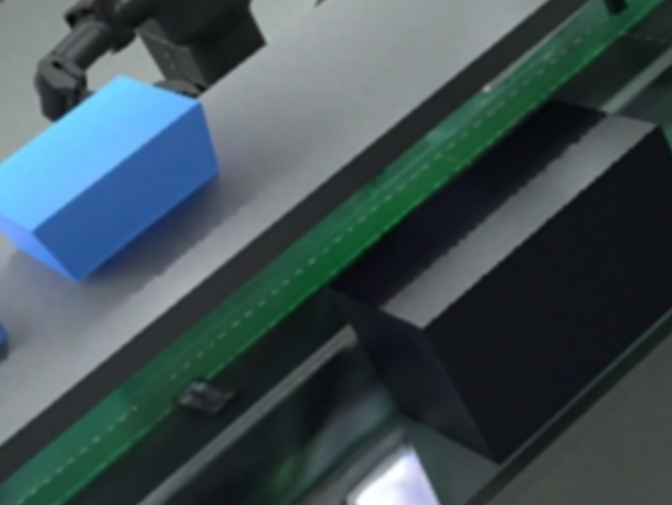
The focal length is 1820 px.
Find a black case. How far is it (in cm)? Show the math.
Position in the image: (499, 340)
Edge pixels: (455, 178), (610, 364)
Apparent size = √((610 - 455)² + (364 - 178)²) = 242 px
True size ≈ 41.6 cm
Distance = focal length × true size / apparent size = 1820 × 41.6 / 242 = 312.9 cm
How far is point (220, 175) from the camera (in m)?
3.286
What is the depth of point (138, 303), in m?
3.029
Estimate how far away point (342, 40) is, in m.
3.526
